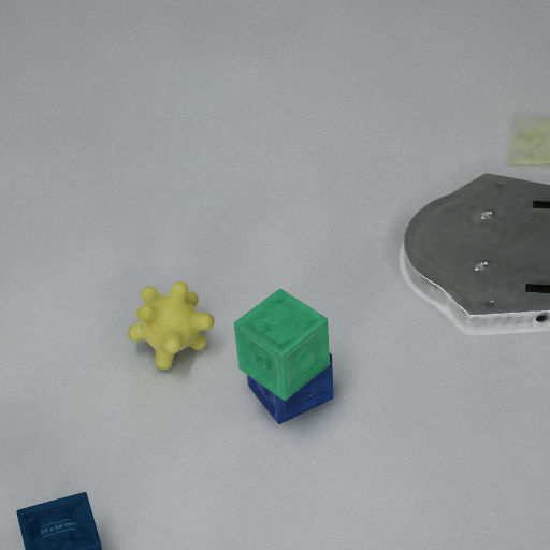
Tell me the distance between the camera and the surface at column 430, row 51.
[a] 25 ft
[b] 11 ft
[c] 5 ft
c
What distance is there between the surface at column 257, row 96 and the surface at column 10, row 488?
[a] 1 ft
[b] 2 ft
b
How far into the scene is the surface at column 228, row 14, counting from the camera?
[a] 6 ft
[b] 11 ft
a
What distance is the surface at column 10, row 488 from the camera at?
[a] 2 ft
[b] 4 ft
b
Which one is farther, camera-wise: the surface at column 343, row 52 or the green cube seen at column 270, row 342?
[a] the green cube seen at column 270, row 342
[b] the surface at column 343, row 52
b
